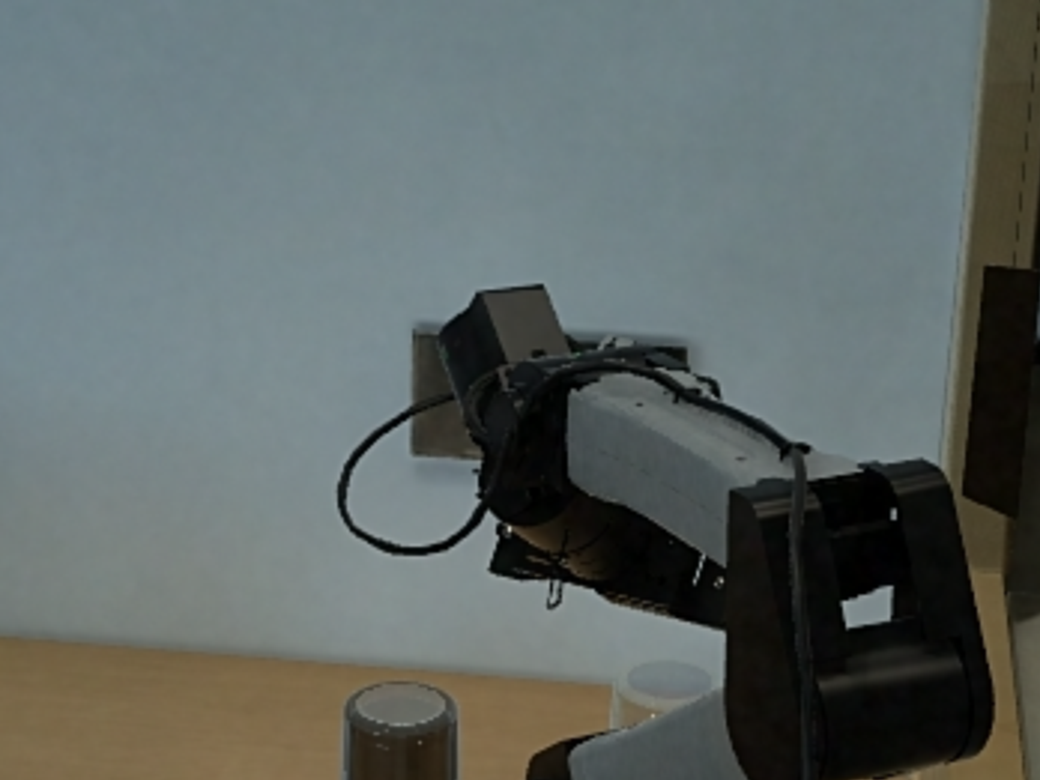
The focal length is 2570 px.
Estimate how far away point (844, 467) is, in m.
1.07
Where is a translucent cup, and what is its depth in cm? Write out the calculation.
Pixel: (390, 754)
Opposite edges: (341, 772), (460, 772)
Size in the image = 460 − 341 = 119 px
Real size ≈ 6.9 cm
Depth = focal length × real size ÷ size in the image = 2570 × 6.9 ÷ 119 = 149.0 cm
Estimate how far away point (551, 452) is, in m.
1.22
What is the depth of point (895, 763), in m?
1.04
